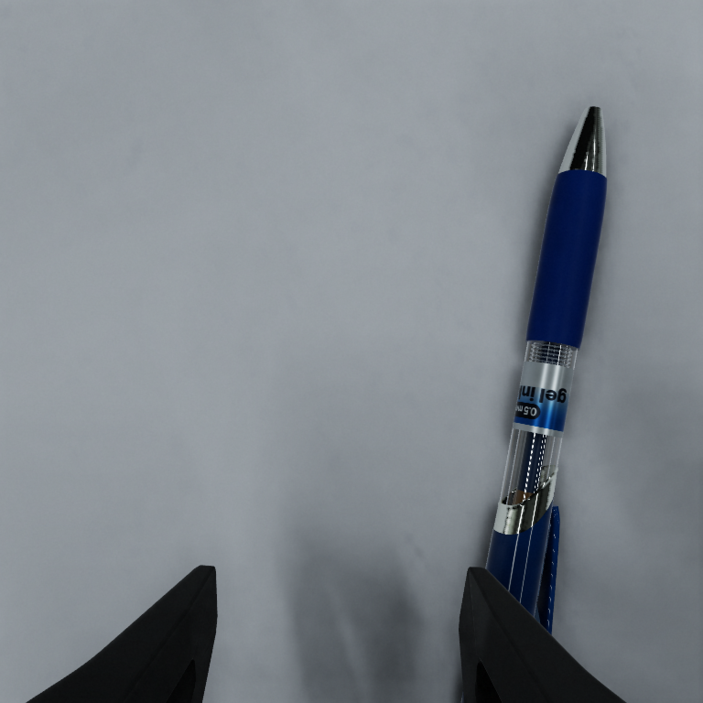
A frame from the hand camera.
**What's the distance to the blue click pen at (530, 455) from the camera position? Roughly is fine.**
5 inches, roughly.

**Say the depth of pixel (339, 395). Roughly is fine.**
About 6 inches from the camera.

**I want to know how far pixel (389, 412) is from the camera. Roughly is fine.**
6 inches or so.

**What's the z-distance of pixel (189, 156) from the camera? Roughly is fine.**
Around 6 inches.

**What distance separates pixel (466, 263) from the camera? Roughly is fine.**
The camera is 6 inches from pixel (466, 263).

**Please estimate how far pixel (645, 204) lies from pixel (466, 263). Roughly is fine.**
2 inches or so.

**Determine whether pixel (267, 415) is located at a distance greater than 10 inches from the camera. Answer yes or no.**
no

**please estimate depth for pixel (654, 158)
Roughly is fine.**
Approximately 6 inches.

